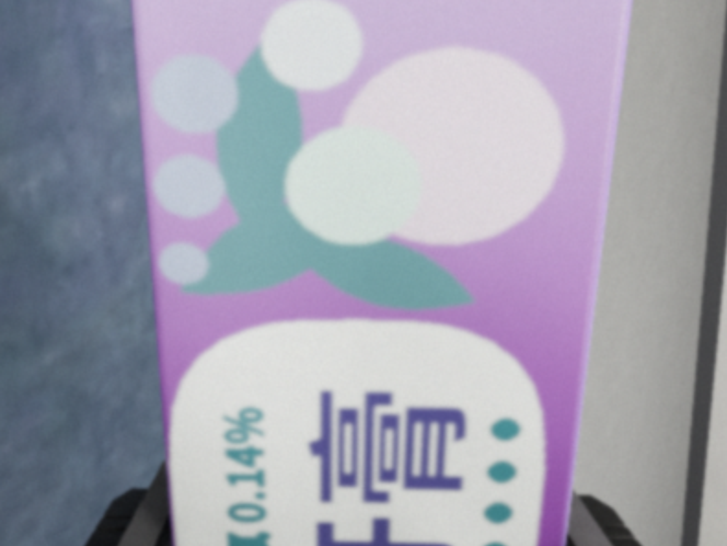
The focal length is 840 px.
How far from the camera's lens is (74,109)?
34.9 centimetres

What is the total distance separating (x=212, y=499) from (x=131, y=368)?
1.004ft

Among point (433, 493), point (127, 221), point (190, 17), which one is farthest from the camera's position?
point (127, 221)

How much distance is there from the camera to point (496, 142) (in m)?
0.10

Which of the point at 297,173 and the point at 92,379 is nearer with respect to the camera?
the point at 297,173

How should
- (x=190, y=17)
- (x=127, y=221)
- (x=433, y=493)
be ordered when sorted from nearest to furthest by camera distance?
1. (x=190, y=17)
2. (x=433, y=493)
3. (x=127, y=221)

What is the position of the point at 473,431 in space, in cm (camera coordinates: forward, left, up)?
(10.8, -1.4, -2.0)

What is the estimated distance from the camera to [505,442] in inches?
4.28

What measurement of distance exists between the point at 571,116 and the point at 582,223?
12 mm

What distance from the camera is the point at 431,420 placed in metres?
0.11

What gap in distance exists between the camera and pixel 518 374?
0.10m

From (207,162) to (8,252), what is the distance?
275mm

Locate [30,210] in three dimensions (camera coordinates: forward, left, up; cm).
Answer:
(34.1, 13.9, 2.6)

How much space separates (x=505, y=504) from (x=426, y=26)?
6.2 centimetres

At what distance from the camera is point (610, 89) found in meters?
0.09

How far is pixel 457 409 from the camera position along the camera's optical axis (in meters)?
0.11

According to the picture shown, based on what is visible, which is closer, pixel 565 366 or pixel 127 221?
pixel 565 366

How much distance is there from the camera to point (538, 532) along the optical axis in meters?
0.11

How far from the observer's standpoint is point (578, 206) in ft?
0.32

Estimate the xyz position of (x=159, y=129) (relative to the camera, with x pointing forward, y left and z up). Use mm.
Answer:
(93, 23, 16)
